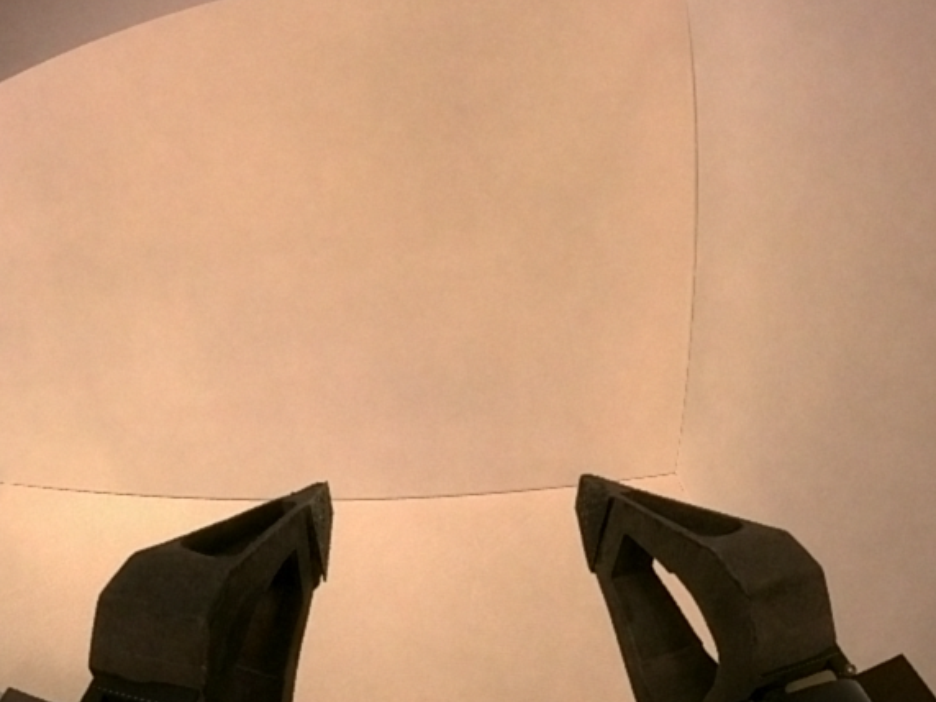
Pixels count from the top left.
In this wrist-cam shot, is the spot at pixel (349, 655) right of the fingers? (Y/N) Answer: N.
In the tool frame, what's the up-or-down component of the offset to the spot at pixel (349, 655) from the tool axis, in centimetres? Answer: 33.3 centimeters down.
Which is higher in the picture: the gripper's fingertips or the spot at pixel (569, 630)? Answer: The gripper's fingertips.
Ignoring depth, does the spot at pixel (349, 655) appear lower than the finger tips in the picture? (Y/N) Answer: Y.
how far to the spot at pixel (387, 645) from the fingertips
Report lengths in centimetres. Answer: 40.3 centimeters.
